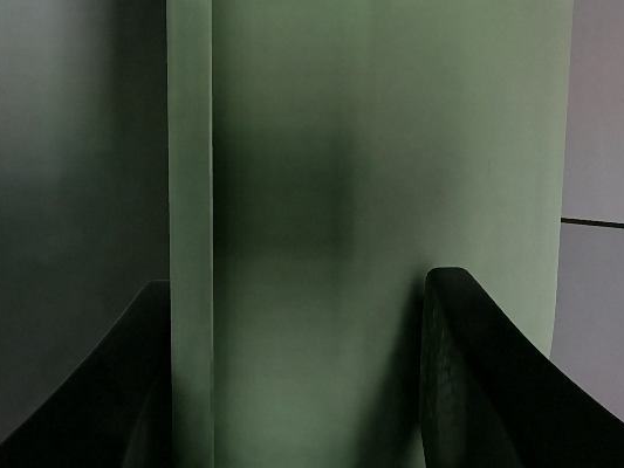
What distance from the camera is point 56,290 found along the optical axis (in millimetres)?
149

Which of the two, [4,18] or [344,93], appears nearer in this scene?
[344,93]

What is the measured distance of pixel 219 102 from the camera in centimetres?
8.6

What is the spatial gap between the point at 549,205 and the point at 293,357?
0.20 m

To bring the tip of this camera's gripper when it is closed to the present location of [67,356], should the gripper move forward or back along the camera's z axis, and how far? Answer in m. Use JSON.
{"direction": "forward", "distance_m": 0.037}

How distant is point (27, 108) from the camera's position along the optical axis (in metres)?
0.14

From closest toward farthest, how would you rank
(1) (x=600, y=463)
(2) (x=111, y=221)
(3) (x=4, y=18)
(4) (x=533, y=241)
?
1. (1) (x=600, y=463)
2. (3) (x=4, y=18)
3. (2) (x=111, y=221)
4. (4) (x=533, y=241)

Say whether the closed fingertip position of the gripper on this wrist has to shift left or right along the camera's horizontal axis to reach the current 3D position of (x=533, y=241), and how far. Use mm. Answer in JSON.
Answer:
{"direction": "right", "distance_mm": 59}

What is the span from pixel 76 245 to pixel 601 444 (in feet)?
0.34

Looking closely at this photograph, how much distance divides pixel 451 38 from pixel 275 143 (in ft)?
0.15

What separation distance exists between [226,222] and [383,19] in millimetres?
27

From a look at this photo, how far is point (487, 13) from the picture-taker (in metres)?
0.15

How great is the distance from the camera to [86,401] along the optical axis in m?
0.08

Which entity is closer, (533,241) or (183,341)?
(183,341)

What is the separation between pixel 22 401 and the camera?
145 mm

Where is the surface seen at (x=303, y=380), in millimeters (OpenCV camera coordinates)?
(-1, 15, 90)

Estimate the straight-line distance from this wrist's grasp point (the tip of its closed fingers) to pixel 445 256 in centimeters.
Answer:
2.4

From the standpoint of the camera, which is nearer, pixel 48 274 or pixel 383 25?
pixel 383 25

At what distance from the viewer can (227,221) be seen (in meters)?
0.09

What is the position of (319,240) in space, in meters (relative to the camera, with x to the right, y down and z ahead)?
(0.001, 0.001, 0.088)

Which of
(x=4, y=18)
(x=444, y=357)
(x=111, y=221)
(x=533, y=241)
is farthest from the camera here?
(x=533, y=241)

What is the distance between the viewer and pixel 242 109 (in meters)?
0.09

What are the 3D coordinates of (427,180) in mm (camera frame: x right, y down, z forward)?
(15, -7, 114)

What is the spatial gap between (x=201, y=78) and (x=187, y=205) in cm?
1.2

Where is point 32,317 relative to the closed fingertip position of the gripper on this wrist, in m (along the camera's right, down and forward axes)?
(-0.047, 0.004, 0.030)

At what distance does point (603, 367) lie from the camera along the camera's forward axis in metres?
0.40
